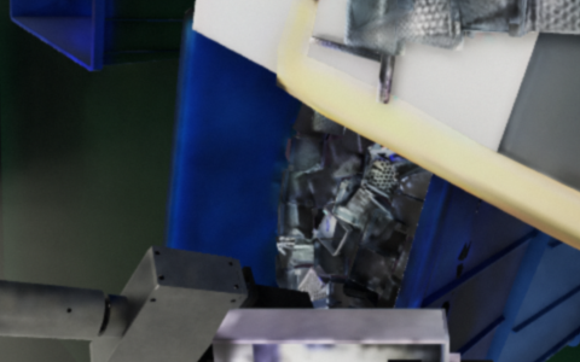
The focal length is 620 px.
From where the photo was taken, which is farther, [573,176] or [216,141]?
[216,141]

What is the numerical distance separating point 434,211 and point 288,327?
0.390m

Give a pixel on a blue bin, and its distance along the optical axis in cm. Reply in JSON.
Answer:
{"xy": [135, 1], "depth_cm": 168.7}

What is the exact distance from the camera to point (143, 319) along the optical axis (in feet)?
1.794

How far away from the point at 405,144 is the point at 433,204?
10.2cm

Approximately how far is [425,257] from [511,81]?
0.695 feet

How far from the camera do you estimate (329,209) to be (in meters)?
0.716

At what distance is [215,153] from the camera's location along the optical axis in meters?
0.784

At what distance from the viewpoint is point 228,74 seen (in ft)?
2.440

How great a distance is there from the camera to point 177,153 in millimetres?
750

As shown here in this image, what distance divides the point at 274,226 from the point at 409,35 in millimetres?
568

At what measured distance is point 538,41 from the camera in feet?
1.051

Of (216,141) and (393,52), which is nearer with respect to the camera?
(393,52)

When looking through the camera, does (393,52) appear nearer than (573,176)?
No

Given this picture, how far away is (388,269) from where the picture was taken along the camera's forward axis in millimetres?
662

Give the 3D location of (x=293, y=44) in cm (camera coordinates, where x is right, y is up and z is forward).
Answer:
(0.4, 10.1, 46.4)

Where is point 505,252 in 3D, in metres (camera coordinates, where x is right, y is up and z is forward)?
(0.250, -0.083, 0.684)

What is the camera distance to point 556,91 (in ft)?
1.041
